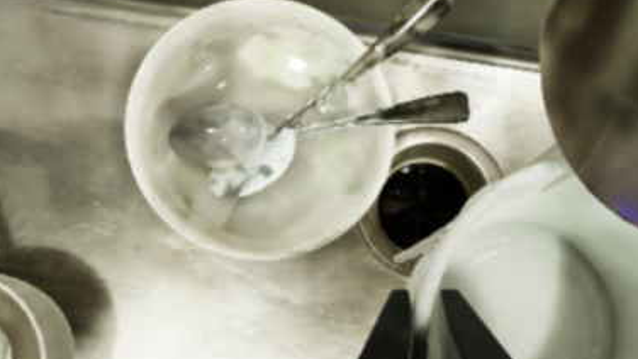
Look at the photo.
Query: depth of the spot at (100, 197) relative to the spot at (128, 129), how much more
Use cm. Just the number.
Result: 6.2
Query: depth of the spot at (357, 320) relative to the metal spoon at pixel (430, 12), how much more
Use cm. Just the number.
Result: 6.5
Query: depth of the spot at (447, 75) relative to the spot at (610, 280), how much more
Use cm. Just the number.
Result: 24.9
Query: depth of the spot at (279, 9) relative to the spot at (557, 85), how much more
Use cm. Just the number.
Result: 29.9
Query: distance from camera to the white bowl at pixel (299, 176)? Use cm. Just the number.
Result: 37.2
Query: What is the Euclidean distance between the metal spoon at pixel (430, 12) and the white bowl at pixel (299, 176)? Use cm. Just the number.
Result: 12.9
